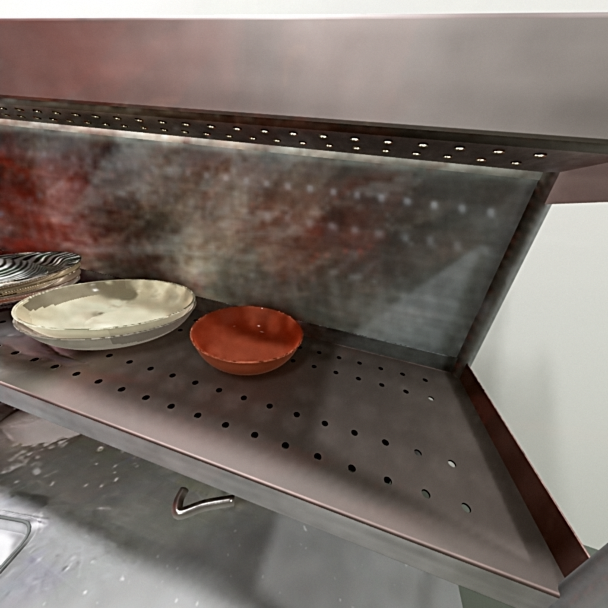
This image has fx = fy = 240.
[request] Looking at this photo, what's the depth of the red bowl seen at column 234, row 336? Tell me briefly.
[reply] Estimated at 42.3 centimeters.
[request] Checking: how far is the surface at column 249, row 559 from my camera right now? Tell me briefly.
[reply] Somewhere near 48.6 centimeters.
[request] Camera distance of the surface at column 180, row 234? Tell me briefly.
[reply] Somewhere near 46.9 centimeters.
